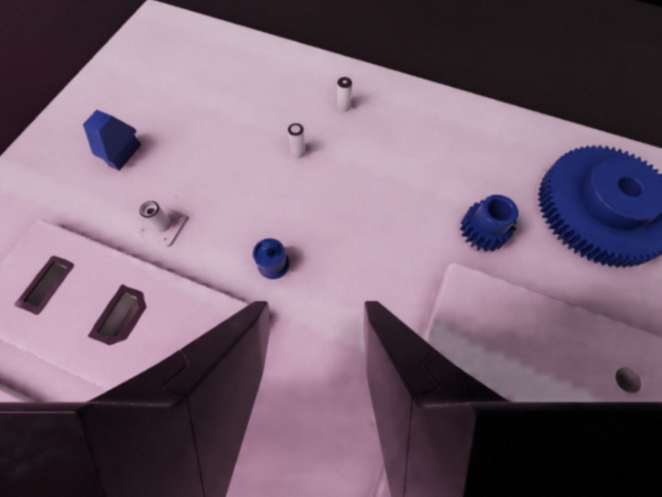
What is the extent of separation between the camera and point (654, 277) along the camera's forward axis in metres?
0.174

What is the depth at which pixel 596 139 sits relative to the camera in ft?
0.675

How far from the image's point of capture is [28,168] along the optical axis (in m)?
0.200

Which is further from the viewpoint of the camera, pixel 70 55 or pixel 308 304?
pixel 70 55

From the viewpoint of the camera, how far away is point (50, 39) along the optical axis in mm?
248

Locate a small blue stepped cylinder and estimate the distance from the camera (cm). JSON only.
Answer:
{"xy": [271, 252], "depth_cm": 16.3}

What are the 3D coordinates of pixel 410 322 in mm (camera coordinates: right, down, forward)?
(34, 32, 167)

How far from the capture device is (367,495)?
0.142 meters

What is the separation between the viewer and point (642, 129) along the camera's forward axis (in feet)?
0.709

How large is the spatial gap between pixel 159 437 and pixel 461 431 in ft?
0.143

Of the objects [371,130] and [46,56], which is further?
[46,56]

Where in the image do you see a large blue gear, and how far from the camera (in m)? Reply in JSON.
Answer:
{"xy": [633, 218], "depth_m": 0.164}

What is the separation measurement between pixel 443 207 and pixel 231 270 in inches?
4.17

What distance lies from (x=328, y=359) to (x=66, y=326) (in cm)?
10.7

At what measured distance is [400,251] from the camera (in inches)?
7.10

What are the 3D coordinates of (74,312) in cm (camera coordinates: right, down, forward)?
(-10.6, 2.6, 16.1)

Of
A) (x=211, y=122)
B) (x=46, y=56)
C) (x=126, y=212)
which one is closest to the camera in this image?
(x=126, y=212)

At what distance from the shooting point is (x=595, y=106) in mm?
223

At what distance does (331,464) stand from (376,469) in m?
0.017
